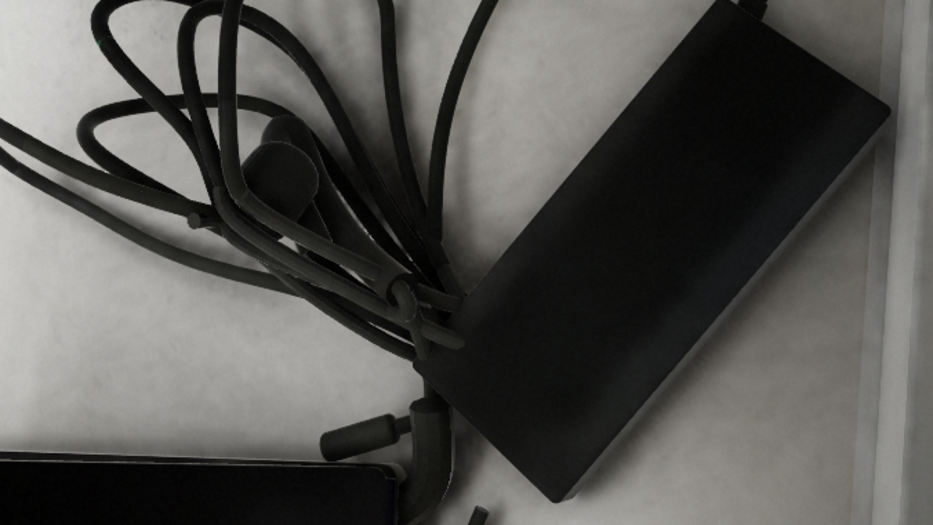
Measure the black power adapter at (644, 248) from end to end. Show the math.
Actual span ≈ 16.6 cm
Opposite edges: (484, 436), (811, 54)
Apparent span = √((811 − 484)² + (436 − 54)²) = 503 px
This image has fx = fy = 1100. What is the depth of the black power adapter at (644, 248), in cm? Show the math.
Distance = focal length × actual span / apparent span = 1100 × 16.6 / 503 = 36.3 cm
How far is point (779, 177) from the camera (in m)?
0.35
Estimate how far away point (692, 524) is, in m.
0.36
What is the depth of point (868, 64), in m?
0.38
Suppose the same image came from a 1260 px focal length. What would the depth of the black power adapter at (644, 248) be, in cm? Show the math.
Distance = focal length × actual span / apparent span = 1260 × 16.6 / 503 = 41.6 cm
